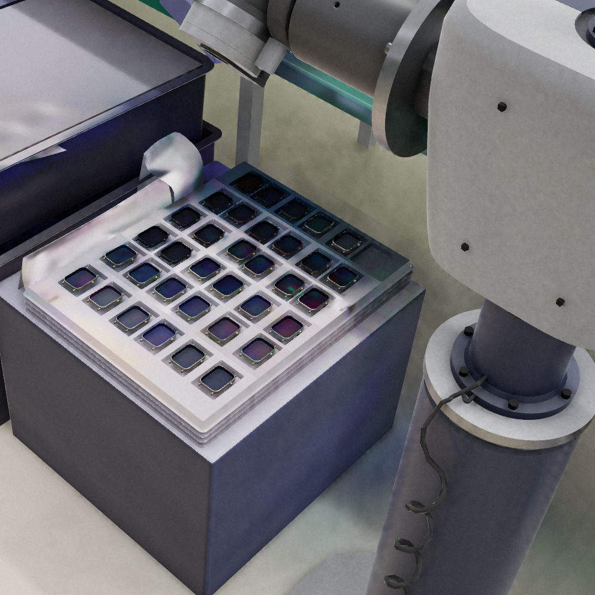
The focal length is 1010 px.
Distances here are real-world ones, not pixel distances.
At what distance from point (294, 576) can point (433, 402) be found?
2.688ft

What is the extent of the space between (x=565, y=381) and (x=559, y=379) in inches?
1.04

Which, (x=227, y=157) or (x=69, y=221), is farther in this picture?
(x=227, y=157)

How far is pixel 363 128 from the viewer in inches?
107.16

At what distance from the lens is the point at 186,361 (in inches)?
60.03

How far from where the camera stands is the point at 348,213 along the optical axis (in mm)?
2532

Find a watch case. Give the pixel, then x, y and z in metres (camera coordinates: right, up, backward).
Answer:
[269,198], at (-0.052, 0.181, -1.836)

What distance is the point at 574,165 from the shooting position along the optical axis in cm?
77.3

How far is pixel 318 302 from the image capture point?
1646 mm

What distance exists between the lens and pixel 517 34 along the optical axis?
2.546 feet

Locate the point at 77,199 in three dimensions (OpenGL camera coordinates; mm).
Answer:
(-388, 173, -1776)

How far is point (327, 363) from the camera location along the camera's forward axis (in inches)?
63.55

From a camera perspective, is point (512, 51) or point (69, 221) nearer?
point (512, 51)

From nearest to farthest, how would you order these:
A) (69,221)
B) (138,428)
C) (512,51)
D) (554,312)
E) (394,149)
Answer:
1. (512,51)
2. (554,312)
3. (394,149)
4. (138,428)
5. (69,221)

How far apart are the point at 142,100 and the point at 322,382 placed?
585 millimetres

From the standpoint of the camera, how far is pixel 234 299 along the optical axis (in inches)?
64.10

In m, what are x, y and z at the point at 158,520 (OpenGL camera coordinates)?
(-0.230, -0.370, -1.669)

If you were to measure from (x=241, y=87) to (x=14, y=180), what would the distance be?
0.723 metres
